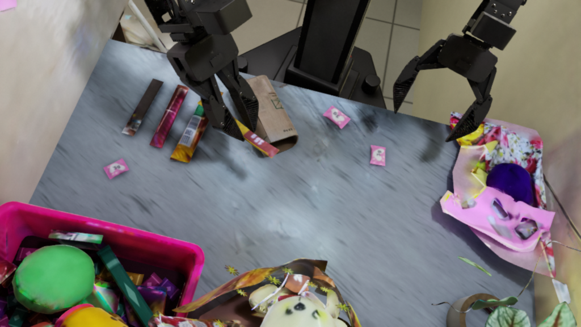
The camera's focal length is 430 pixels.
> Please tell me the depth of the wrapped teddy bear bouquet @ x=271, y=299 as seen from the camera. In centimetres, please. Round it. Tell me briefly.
Approximately 51 centimetres.
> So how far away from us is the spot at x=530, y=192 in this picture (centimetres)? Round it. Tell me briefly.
Around 74 centimetres.
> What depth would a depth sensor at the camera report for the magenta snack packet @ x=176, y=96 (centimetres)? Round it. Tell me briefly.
It's about 80 centimetres away.
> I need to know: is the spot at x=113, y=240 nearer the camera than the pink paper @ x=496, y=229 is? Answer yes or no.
yes
